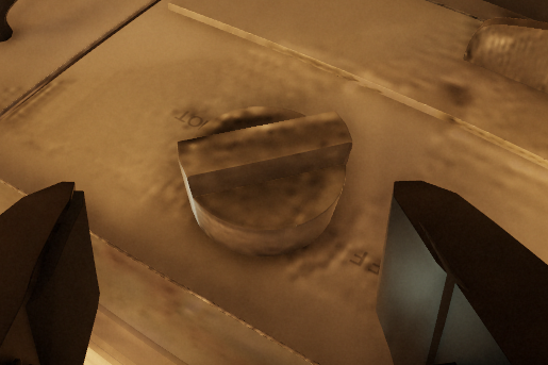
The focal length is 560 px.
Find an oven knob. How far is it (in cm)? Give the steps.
Location: (237, 177)
Endpoints: (184, 181), (344, 181)
Apparent size = 344 - 184 = 160 px
Real size ≈ 3.9 cm
Distance = focal length * real size / apparent size = 560 * 3.9 / 160 = 13.7 cm
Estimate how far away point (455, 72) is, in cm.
18.3
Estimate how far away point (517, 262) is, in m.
0.07
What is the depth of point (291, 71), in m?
0.19
